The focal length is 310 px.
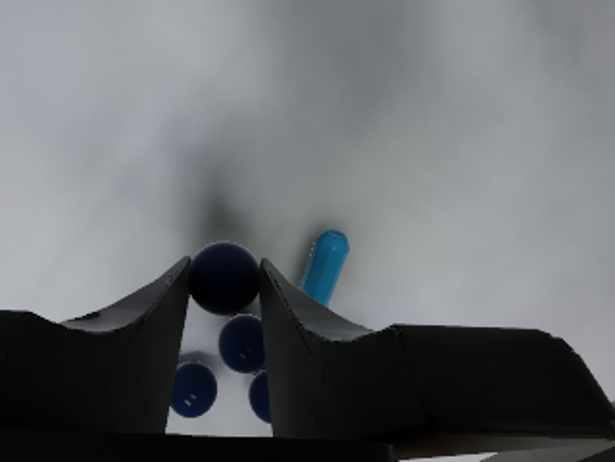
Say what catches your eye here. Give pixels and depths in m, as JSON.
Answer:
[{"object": "dark blue ball", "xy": [216, 264], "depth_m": 0.121}, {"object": "blue stick", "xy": [331, 245], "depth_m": 0.165}]

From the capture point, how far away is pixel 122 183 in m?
0.14

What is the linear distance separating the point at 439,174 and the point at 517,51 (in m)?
0.06

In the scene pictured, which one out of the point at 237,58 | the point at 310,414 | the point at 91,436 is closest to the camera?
the point at 91,436

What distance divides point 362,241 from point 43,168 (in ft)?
0.57

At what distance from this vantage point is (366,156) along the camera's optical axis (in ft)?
0.54

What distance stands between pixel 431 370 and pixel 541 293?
0.23 metres

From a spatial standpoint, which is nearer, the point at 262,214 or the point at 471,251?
the point at 262,214

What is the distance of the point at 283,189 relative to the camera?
0.533 feet

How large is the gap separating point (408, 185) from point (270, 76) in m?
0.09

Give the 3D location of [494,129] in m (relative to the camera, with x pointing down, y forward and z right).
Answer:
(-0.048, 0.175, 0.083)

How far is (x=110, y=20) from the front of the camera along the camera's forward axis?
0.370 feet

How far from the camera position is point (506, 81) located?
0.544 feet

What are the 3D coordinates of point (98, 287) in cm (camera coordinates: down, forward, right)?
(3.5, 16.1, -12.8)

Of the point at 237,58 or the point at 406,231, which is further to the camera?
the point at 406,231

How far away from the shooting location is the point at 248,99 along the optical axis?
14.0 cm

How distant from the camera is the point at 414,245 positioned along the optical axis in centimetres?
19.6

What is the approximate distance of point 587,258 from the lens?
225 millimetres
